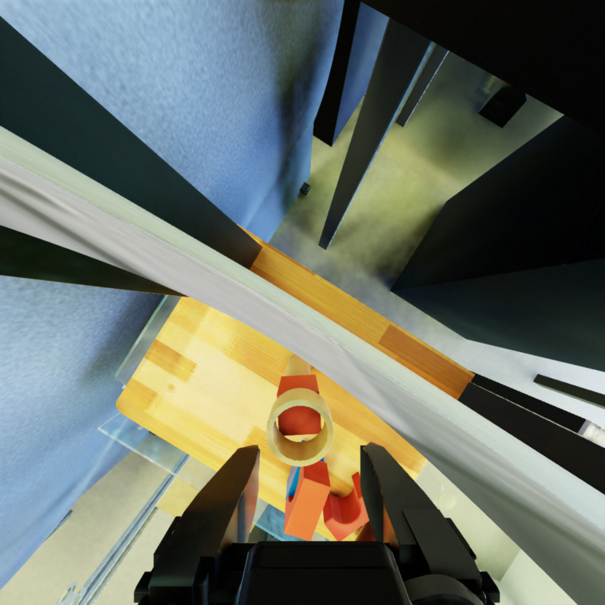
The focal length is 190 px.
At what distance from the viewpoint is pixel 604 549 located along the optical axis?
16 mm

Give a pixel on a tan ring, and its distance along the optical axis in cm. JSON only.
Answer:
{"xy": [318, 444], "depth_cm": 11.7}

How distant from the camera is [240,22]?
0.633ft

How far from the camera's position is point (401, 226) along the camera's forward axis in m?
0.78

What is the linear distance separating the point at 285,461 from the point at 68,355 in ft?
0.98

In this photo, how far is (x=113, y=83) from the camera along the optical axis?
14.5 cm

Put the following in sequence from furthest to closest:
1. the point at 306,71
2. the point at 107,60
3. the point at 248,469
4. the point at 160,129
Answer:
1. the point at 306,71
2. the point at 160,129
3. the point at 107,60
4. the point at 248,469

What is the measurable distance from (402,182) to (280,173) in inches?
22.08

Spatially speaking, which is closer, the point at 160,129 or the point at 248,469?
the point at 248,469

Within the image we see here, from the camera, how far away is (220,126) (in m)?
0.24

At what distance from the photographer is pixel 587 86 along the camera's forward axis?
0.291ft

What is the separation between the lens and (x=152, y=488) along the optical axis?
78.8 centimetres

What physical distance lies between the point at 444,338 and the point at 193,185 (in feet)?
3.20

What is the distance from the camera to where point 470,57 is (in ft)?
0.32

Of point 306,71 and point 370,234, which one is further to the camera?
point 370,234

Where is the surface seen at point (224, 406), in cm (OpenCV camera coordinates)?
(-10.4, 13.8, 24.5)

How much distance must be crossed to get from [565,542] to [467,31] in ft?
0.59

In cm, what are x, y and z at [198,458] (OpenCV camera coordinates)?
(-13.8, 20.6, 24.5)
